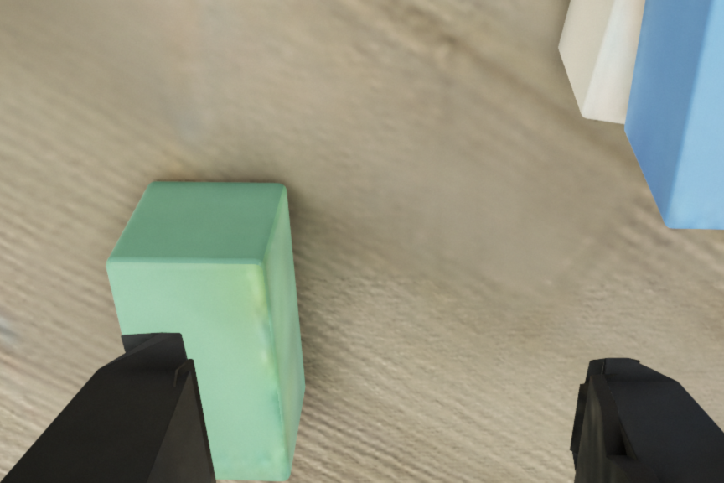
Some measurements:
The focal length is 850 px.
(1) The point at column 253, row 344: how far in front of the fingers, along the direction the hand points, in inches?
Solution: About 1.5 inches
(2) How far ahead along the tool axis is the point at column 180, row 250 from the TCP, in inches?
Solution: About 1.7 inches
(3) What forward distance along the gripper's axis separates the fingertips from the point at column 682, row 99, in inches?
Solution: About 0.5 inches
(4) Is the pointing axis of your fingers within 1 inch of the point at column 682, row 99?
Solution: No
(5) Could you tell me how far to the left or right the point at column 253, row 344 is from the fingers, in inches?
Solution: Left: 1.1 inches
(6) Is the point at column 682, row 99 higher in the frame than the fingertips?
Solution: Yes
